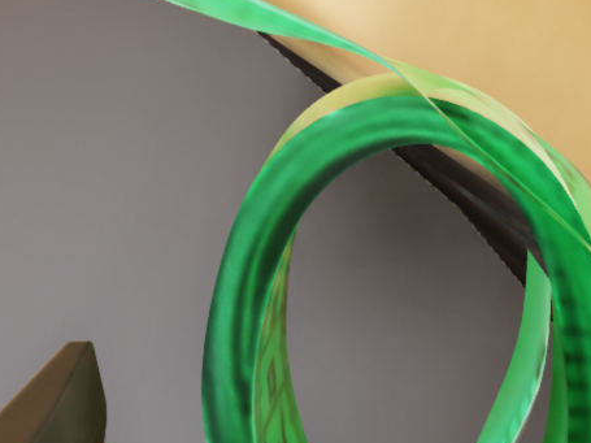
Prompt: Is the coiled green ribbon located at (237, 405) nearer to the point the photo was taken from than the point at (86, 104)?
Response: yep

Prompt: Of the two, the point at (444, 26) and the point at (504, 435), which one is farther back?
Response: the point at (444, 26)

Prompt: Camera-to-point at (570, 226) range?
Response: 12.1 cm

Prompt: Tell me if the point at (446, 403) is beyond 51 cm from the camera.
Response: nope

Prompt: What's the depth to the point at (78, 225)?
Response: 21.0 cm

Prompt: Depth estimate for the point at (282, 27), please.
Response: 11.7 cm

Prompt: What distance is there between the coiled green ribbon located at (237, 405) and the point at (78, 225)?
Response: 9.0 cm

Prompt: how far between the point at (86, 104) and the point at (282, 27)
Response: 9.5 cm

